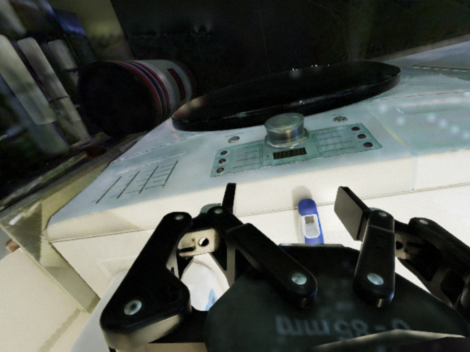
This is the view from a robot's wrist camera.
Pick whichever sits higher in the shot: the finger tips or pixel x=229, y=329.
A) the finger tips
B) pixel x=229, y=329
A

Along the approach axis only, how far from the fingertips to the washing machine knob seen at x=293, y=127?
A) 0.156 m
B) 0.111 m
B

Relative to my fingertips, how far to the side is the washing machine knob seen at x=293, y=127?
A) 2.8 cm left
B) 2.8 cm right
B

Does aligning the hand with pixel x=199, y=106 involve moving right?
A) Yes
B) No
B

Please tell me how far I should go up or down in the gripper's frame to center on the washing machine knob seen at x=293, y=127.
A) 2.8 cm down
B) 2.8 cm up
B

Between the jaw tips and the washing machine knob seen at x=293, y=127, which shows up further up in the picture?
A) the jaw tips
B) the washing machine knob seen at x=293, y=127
B

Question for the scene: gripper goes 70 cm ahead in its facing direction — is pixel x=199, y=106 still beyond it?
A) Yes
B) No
B

